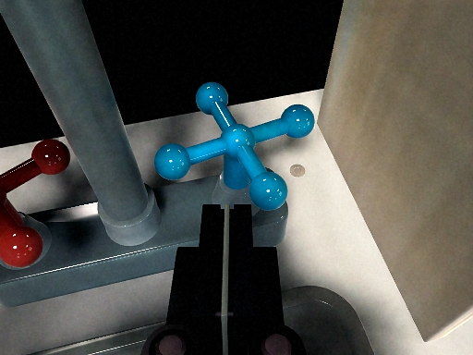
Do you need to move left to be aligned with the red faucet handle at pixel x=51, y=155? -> Yep.
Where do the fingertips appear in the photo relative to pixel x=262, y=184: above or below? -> Below.
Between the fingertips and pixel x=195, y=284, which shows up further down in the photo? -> Pixel x=195, y=284.
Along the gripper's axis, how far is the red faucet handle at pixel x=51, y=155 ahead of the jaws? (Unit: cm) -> 2.5 cm.
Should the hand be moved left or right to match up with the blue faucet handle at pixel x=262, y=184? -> Right.
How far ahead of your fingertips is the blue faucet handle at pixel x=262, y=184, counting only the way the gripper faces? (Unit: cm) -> 1.1 cm.
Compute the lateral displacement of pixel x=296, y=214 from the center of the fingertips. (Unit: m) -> Right: 0.031 m.
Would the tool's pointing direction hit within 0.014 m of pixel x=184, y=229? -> Nope.
